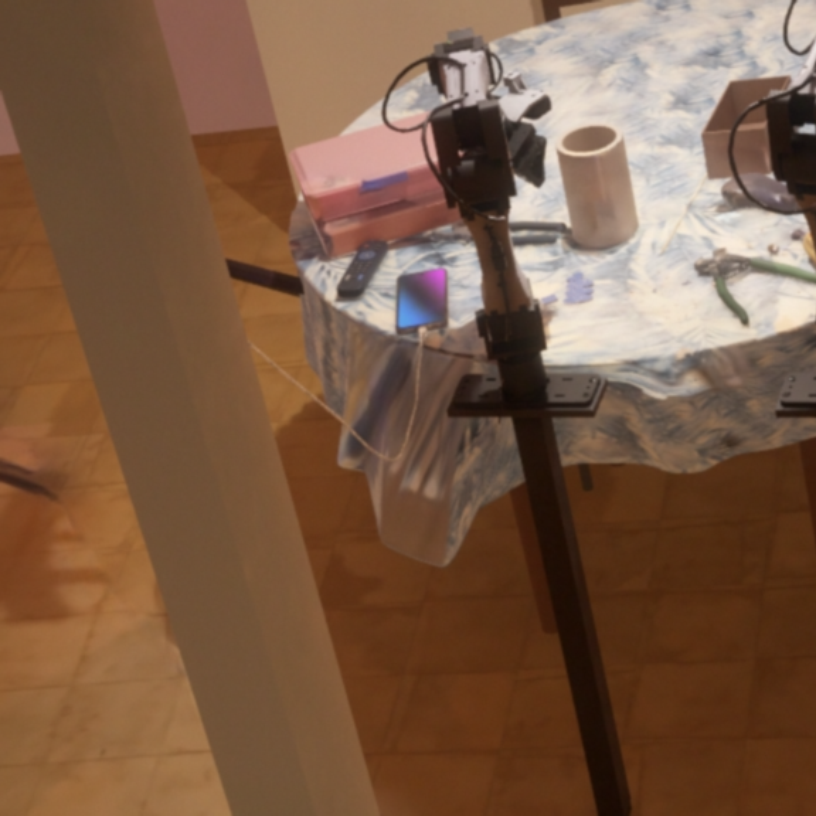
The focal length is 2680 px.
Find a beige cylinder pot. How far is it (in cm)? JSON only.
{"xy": [591, 221], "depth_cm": 398.6}
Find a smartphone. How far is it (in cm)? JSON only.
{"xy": [415, 296], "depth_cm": 396.3}
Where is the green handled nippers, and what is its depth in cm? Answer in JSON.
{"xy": [711, 264], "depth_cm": 388.1}
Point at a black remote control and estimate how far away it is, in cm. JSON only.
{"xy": [363, 274], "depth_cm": 402.9}
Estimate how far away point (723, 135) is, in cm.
407.7
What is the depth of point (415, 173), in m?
4.107
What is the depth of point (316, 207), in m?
4.095
